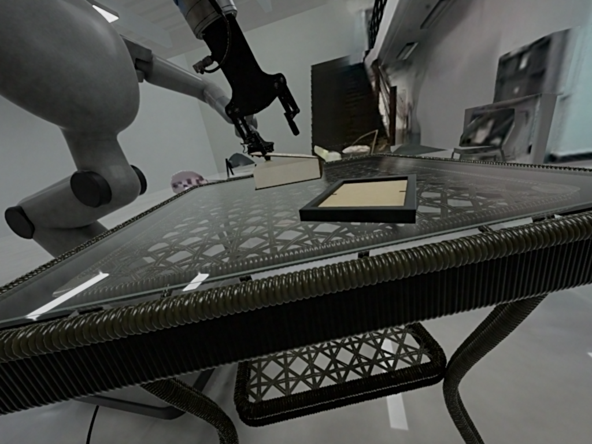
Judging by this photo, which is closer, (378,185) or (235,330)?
(235,330)

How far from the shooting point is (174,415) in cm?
61.9

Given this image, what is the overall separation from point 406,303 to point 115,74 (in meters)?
0.82

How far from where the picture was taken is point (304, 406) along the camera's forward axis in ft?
1.19

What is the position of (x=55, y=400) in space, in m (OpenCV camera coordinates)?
(-0.165, 0.123, 0.149)

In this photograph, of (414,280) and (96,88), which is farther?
(96,88)

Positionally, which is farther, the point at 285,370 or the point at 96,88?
the point at 96,88

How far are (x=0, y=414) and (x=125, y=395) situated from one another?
68.1 cm

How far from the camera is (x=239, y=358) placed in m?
0.15

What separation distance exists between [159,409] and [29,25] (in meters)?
0.94

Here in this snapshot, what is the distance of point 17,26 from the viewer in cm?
41.9

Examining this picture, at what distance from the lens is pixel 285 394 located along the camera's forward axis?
39.0cm

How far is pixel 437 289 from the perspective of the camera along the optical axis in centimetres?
15.5

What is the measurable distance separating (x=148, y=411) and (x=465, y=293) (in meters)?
0.88

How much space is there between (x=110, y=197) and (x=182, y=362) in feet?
2.17

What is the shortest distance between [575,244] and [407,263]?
128 mm

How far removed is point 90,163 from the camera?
0.58m

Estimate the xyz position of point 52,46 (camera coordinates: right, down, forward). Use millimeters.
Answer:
(-509, -367, 455)

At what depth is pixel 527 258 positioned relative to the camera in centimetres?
15.6

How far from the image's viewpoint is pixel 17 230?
707 mm

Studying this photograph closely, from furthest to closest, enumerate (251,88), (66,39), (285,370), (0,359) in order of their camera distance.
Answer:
(66,39)
(285,370)
(251,88)
(0,359)

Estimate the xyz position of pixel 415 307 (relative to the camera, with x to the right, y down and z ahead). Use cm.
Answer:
(8.7, 6.2, 15.8)

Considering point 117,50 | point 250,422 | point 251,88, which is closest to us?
point 251,88
